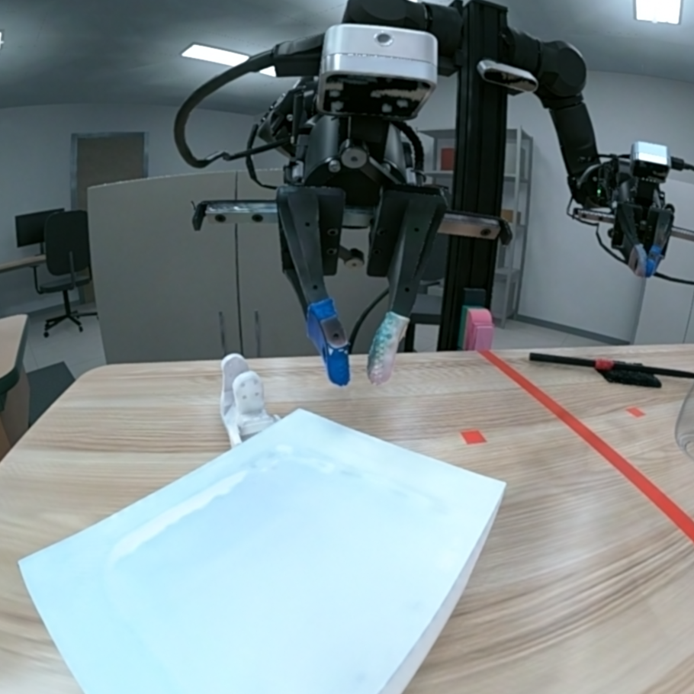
Quick one: depth of the white box @ (217, 583)?
Answer: 3.8 inches
How far does the white box @ (217, 583) sit from the black rod @ (595, 364)?
Answer: 20.3 inches
Judge whether the black rod @ (595, 364) lies more than 30 inches away from the camera.
Answer: no
